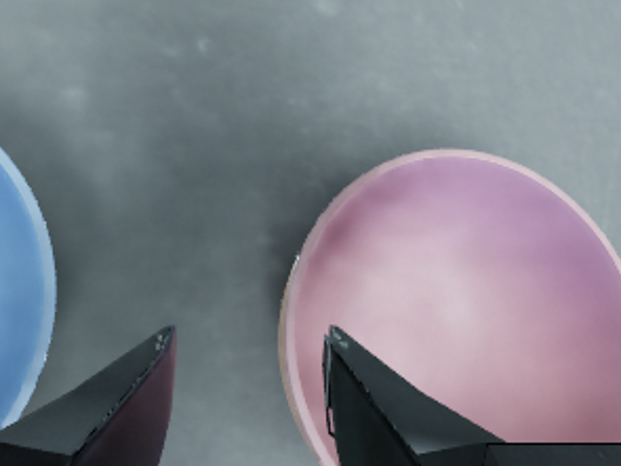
**Question:** If I'm looking through this camera, how far away is point (497, 279)? Tell me briefly.
**Answer:** The camera sees point (497, 279) at a depth of 27.7 cm.

**Question:** how far away is point (495, 319) from the camera in this shot
Tell me briefly.
**Answer:** In camera coordinates, point (495, 319) has a depth of 28.0 cm.

**Question:** Quick one: depth of point (148, 146)? Tell me briefly.
**Answer:** Measured from the camera, point (148, 146) is 26.6 cm away.

**Question:** Would you say point (236, 363) or point (436, 26) is farther from the camera? Tell me briefly.
**Answer:** When point (236, 363) and point (436, 26) are compared by camera distance, the farther is point (436, 26).

**Question:** Checking: how far is point (125, 325) from my camera right now? Tell me briefly.
**Answer:** Point (125, 325) has a depth from the camera of 24.1 cm.

**Question:** Point (365, 329) is how far from the camera? Tell me briefly.
**Answer:** Point (365, 329) has a depth from the camera of 27.2 cm.

**Question:** I want to know how far point (436, 26) is from point (236, 363). Tell me briefly.
**Answer:** The distance separating point (436, 26) and point (236, 363) is roughly 22.1 cm.

